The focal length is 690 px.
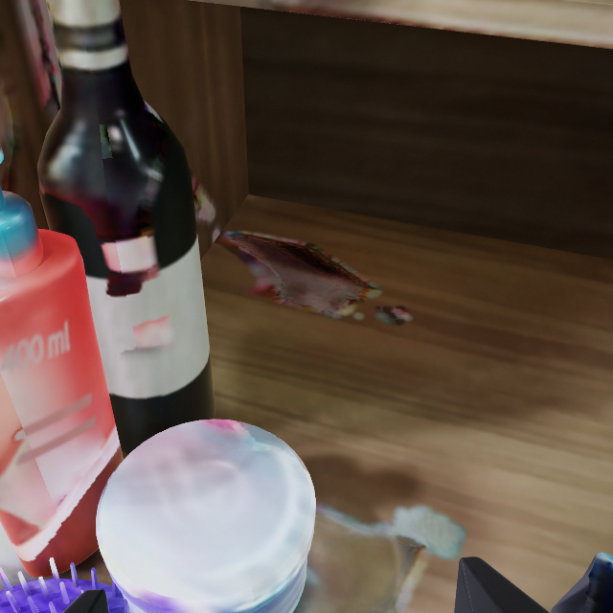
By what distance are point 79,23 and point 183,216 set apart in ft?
0.30

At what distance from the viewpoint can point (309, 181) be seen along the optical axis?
1.976 feet

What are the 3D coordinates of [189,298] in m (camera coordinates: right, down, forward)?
(-0.059, -0.004, 0.344)

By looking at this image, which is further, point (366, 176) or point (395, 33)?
point (366, 176)

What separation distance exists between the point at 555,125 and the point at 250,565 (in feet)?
1.27

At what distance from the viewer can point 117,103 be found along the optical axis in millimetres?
282

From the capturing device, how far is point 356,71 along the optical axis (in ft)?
1.73

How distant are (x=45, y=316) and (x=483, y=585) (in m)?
0.21

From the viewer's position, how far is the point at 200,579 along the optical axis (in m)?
0.28

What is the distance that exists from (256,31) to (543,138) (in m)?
0.23

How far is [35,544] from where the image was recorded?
0.32 m

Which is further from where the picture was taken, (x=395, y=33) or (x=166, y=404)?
(x=395, y=33)

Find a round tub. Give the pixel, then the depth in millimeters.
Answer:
(154, 526), 299 millimeters

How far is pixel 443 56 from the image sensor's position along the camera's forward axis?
502 mm

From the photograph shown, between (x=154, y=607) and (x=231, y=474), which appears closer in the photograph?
(x=154, y=607)

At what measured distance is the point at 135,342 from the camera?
0.34 metres

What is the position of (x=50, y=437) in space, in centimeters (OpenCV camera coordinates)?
(-10.8, 5.5, 29.1)

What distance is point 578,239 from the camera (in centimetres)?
56.0
